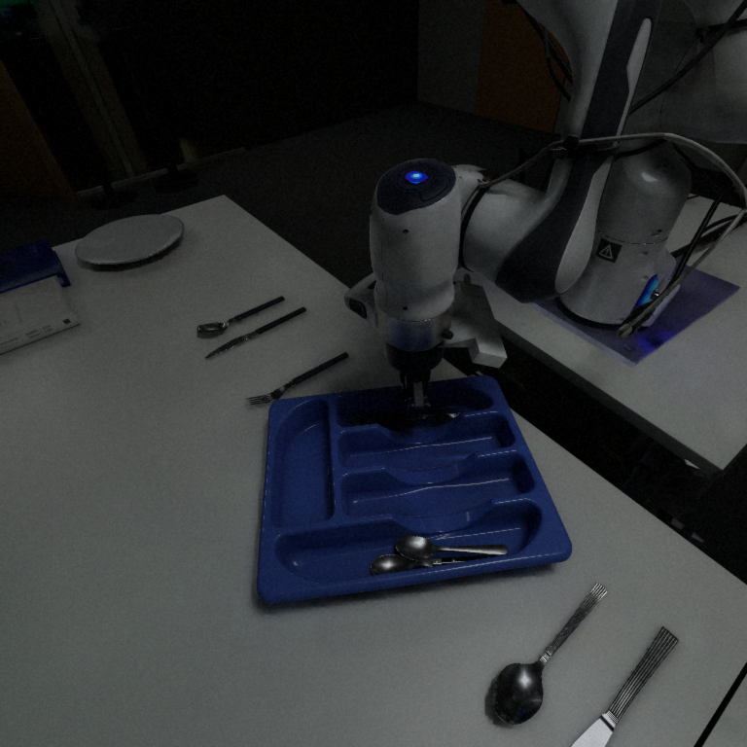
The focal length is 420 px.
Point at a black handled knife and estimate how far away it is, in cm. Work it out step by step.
Pixel: (212, 353)
Endpoints: (207, 355), (306, 308)
Apparent size = sqrt((306 - 207)^2 + (355 - 308)^2) = 110 px
True size: about 21.3 cm
Distance from the camera = focal length * true size / apparent size = 420 * 21.3 / 110 = 81.3 cm
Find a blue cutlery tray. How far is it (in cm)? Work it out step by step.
Pixel: (358, 480)
Endpoints: (262, 503), (537, 467)
Apparent size = sqrt((537 - 262)^2 + (503 - 467)^2) = 277 px
True size: about 34.6 cm
Distance from the camera = focal length * true size / apparent size = 420 * 34.6 / 277 = 52.5 cm
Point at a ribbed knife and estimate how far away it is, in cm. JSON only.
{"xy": [605, 725], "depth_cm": 39.0}
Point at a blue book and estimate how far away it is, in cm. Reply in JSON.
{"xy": [17, 262], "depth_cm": 101.0}
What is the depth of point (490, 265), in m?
0.41
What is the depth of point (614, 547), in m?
0.51
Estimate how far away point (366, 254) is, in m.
2.49
